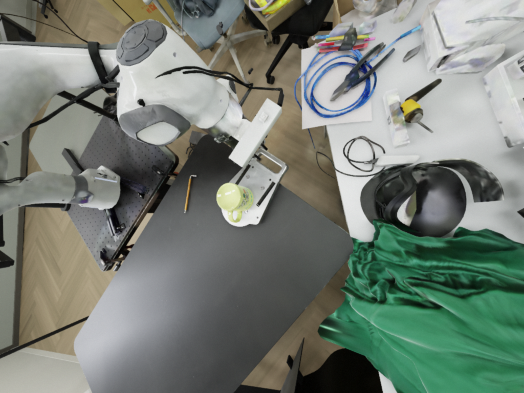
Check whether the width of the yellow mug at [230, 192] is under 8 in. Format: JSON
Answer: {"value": true}
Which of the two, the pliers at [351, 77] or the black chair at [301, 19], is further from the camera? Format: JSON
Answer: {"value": "black chair"}
